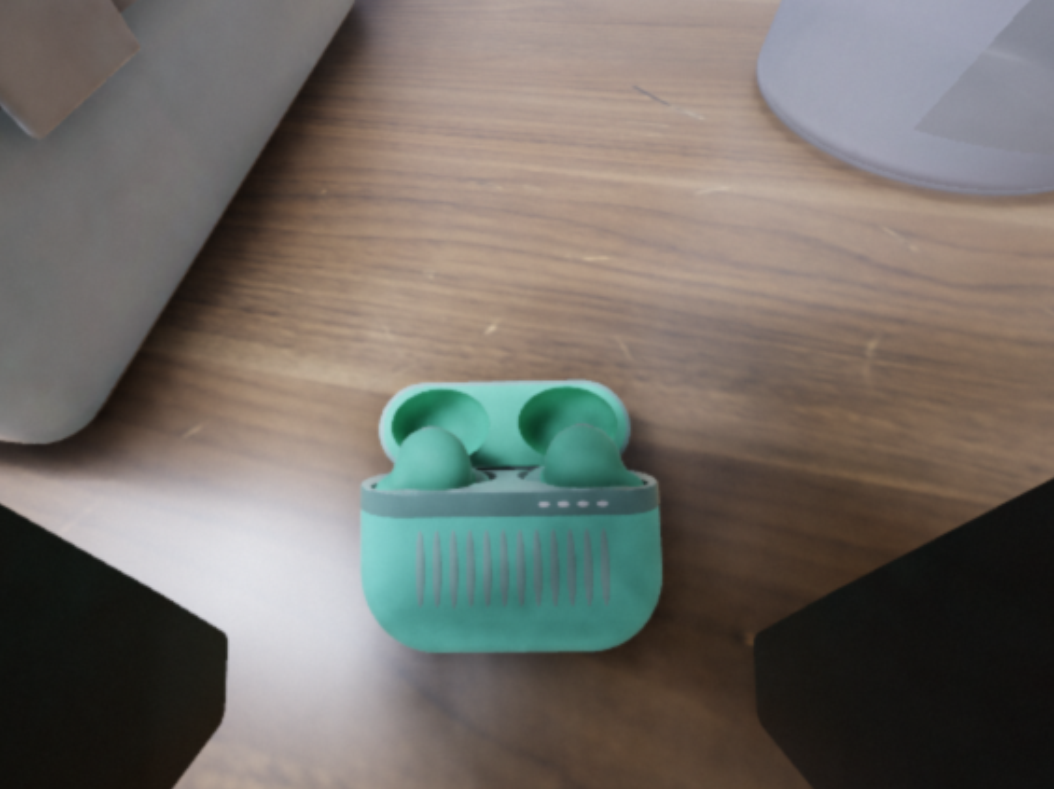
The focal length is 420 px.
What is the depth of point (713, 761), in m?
0.078
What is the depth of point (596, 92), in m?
0.198
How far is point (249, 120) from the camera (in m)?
0.167
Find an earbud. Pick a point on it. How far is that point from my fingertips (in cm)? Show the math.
Where the fingertips would meet: pixel (490, 671), depth ≈ 5.9 cm
Earbud: pixel (446, 454), depth ≈ 8.0 cm
Ahead = object depth - fingertip depth = 8.0 - 5.9 = 2.1 cm
Right of the fingertips ≈ -0.8 cm
Down from the fingertips ≈ -2.6 cm
Total distance = √(ahead² + right² + down²) = √(2.1² + (-0.8)² + (-2.6)²) = 3.4 cm
